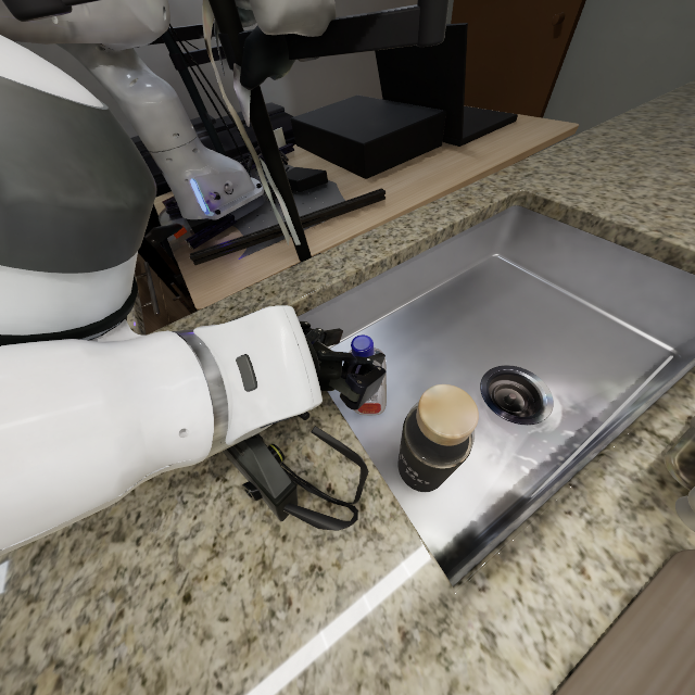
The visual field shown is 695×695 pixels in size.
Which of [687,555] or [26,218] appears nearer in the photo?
[26,218]

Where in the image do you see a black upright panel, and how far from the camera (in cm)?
(438, 76), 72.3 cm

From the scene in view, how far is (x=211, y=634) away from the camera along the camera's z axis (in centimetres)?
20.6

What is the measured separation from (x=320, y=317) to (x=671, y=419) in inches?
18.10

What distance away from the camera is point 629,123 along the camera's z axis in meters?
0.66

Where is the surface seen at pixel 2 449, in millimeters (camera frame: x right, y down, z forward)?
(-118, 35, 90)

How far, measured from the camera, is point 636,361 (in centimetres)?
47.1

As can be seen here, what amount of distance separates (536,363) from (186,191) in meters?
0.84

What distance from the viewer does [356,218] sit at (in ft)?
2.09

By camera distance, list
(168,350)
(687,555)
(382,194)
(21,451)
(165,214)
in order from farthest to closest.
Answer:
(165,214) → (382,194) → (687,555) → (168,350) → (21,451)

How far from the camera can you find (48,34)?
1.226ft

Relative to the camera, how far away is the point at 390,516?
0.780 feet

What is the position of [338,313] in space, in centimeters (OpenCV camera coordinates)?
(-1.8, -6.8, 51.9)

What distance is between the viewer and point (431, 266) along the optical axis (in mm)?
580

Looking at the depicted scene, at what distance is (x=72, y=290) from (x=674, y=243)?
2.288 ft

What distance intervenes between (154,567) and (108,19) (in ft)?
2.41

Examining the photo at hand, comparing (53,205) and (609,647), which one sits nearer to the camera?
(53,205)

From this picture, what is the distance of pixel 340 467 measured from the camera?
0.27 m
